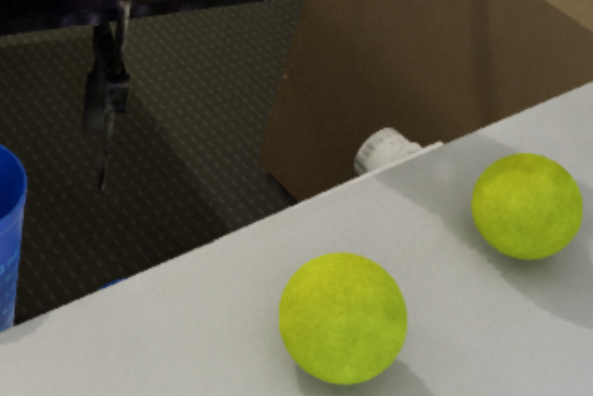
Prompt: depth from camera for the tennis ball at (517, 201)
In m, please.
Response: Looks like 0.536 metres.

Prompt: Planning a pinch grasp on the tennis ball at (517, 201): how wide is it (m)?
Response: Best guess: 0.064 metres.

